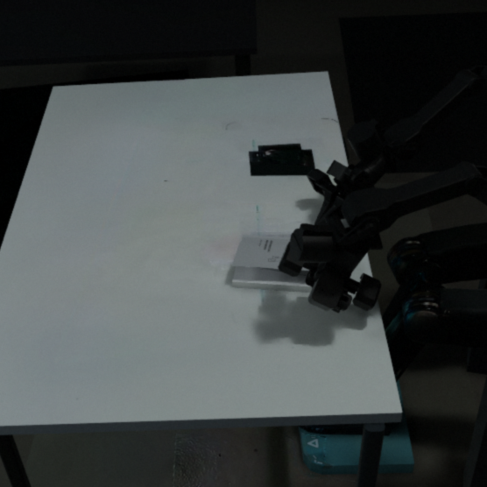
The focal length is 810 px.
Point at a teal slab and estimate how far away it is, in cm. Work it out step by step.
Location: (341, 458)
Endpoints: (324, 474), (330, 434)
Apparent size = sqrt((330 - 324)^2 + (474 - 434)^2) = 40 px
Real size: about 11.1 cm
Depth = focal length * real size / apparent size = 810 * 11.1 / 40 = 224.8 cm
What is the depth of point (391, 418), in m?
1.350
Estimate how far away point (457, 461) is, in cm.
213.7
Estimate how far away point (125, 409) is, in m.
1.387
